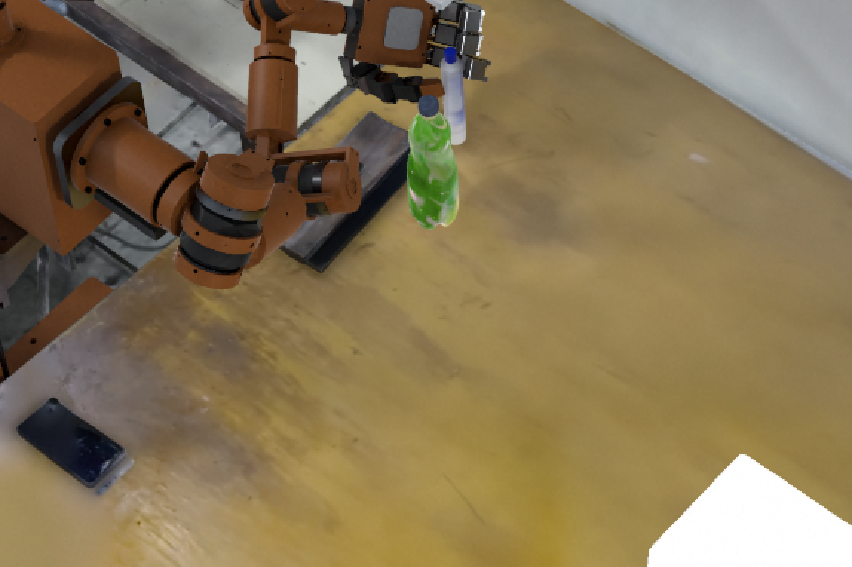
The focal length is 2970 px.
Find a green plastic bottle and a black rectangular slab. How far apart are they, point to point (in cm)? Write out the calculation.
Green plastic bottle: at (429, 135), depth: about 427.9 cm
Black rectangular slab: at (64, 426), depth: about 424.5 cm
Gap across the image: about 66.9 cm
Depth gap = 427.9 - 424.5 = 3.4 cm
Total distance = sqrt(gap across the image^2 + depth gap^2) = sqrt(66.9^2 + 3.4^2) = 67.0 cm
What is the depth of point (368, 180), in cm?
448.3
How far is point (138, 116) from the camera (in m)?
4.010
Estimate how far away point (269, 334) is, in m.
4.343
